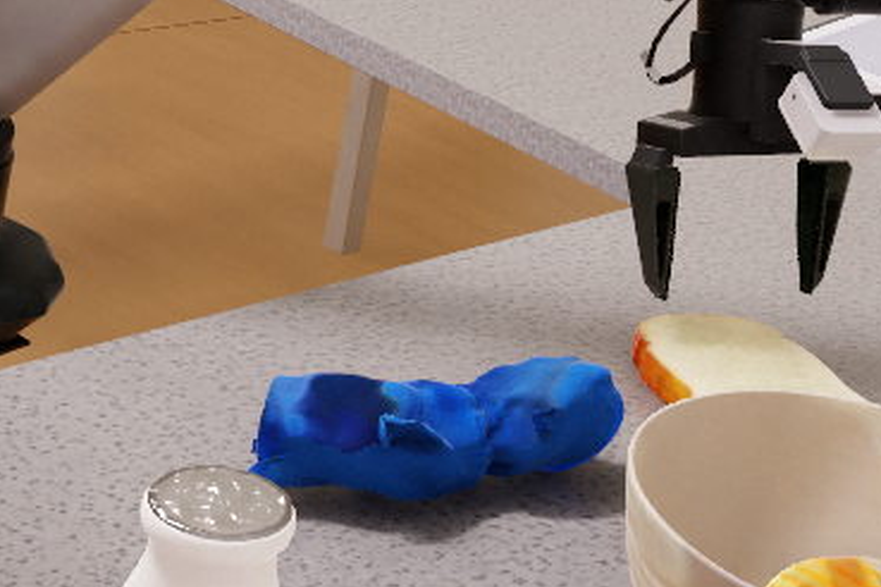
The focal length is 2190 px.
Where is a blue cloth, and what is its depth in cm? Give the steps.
Position in the image: (469, 435)
Opposite edges: (432, 381), (441, 496)
Size in pixels = √((441 − 432)² + (496 − 381)²) = 115 px
Physical size ≈ 5.1 cm
Depth = focal length × physical size / size in pixels = 2190 × 5.1 / 115 = 97.1 cm
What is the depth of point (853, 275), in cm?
136.5
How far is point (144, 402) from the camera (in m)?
1.022
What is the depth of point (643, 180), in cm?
113.9
